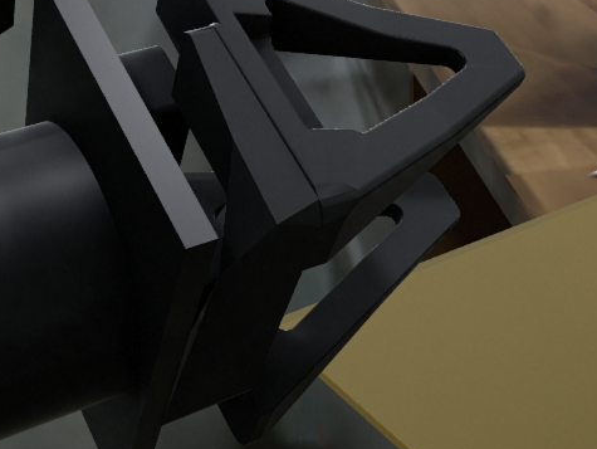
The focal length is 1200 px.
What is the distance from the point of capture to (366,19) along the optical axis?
9.92 inches

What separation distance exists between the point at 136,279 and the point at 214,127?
32 millimetres

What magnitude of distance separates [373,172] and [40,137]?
2.53 inches

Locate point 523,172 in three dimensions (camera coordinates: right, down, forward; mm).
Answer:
(85, -20, 455)

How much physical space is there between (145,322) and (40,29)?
0.059 meters

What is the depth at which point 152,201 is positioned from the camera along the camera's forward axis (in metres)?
0.197

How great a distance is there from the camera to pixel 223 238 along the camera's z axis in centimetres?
21.4

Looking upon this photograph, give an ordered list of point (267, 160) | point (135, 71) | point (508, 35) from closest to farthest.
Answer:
point (267, 160) < point (135, 71) < point (508, 35)

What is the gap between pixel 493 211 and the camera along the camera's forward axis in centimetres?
110.3

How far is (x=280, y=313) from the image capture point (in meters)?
0.232

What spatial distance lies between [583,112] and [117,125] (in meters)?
0.337

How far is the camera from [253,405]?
10.47 inches

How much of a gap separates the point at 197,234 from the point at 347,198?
3.0 cm

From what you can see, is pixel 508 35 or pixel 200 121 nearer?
pixel 200 121

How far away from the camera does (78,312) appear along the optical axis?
0.215 metres

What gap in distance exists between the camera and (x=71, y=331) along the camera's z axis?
0.707ft

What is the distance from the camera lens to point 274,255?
0.214 meters

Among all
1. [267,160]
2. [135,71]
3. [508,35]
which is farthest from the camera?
[508,35]

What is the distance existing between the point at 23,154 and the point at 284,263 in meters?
0.053

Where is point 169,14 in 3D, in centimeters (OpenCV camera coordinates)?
(-2.7, -4.3, 24.3)

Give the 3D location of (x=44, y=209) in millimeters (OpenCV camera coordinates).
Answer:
(-46, -3, 215)

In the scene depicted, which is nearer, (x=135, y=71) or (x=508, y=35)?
(x=135, y=71)
